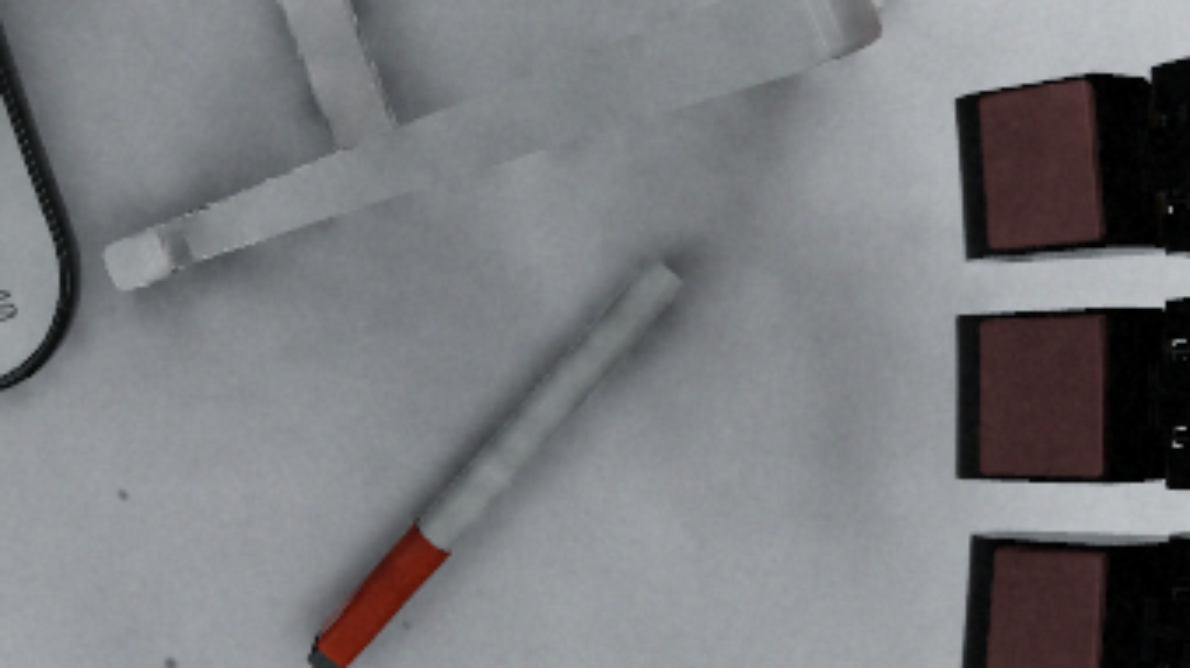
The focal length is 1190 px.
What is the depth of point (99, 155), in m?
0.269
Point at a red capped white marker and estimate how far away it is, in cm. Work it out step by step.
Location: (558, 400)
Endpoints: (430, 541), (669, 269)
Apparent size = sqrt((669 - 430)^2 + (541 - 269)^2) = 362 px
Physical size ≈ 8.1 cm
Depth = focal length * physical size / apparent size = 1190 * 8.1 / 362 = 26.6 cm
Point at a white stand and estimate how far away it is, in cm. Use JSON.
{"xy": [806, 22], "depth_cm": 11.9}
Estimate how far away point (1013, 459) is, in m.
0.163
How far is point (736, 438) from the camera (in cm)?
27.1
